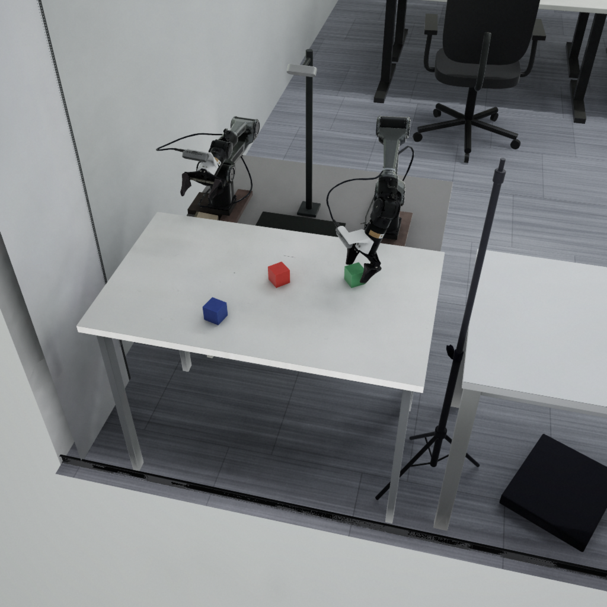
[request] Which lies at a shorter distance from the camera: the spot at pixel (336, 475) or the blue cube located at (218, 314)?
[A] the blue cube located at (218, 314)
[B] the spot at pixel (336, 475)
[reply] A
[request] How far is the blue cube located at (218, 314) from the red cube located at (275, 272)?
[A] 0.24 meters
[B] 0.37 meters
[reply] A
[request] Identify the one closer to the camera: the spot at pixel (330, 432) or the red cube located at (275, 272).
[A] the red cube located at (275, 272)
[B] the spot at pixel (330, 432)
[reply] A
[request] Estimate the distance from the camera to the spot at pixel (449, 232).
[A] 7.27 meters
[B] 14.57 meters
[C] 3.63 meters
[reply] C
[request] Give me the difference in range between the spot at pixel (304, 438) and the spot at pixel (533, 318), the first being farther.
[A] 0.33 meters
[B] 0.10 meters
[C] 0.18 meters
[D] 0.59 meters
[reply] D
[request] Let me know the depth of the spot at pixel (58, 472).
[A] 2.53 meters
[B] 3.71 meters
[reply] A
